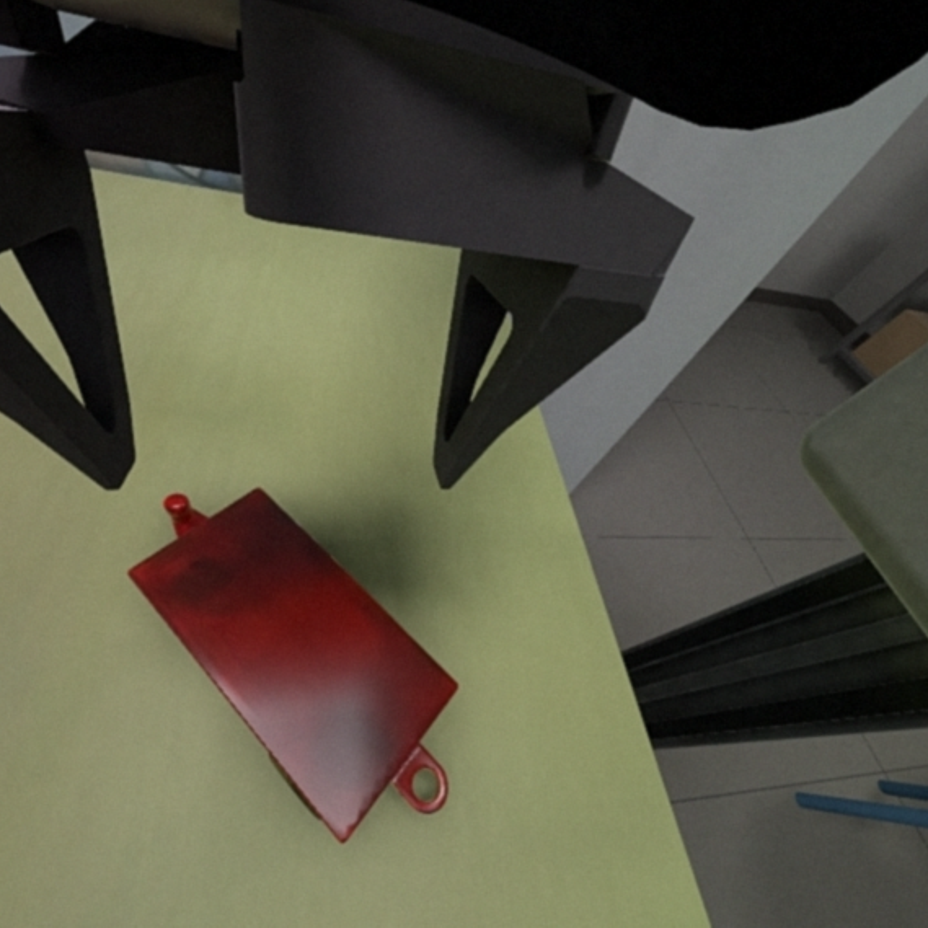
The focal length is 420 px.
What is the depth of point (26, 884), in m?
0.168
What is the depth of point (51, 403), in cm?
8.5
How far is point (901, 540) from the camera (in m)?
0.175
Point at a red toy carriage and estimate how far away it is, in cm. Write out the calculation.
Location: (269, 586)
Edges: (173, 526), (441, 808)
Size in pixels = √((441 - 173)² + (808 - 526)²) = 389 px
Physical size ≈ 19.3 cm
Depth = focal length × physical size / size in pixels = 420 × 19.3 / 389 = 20.8 cm
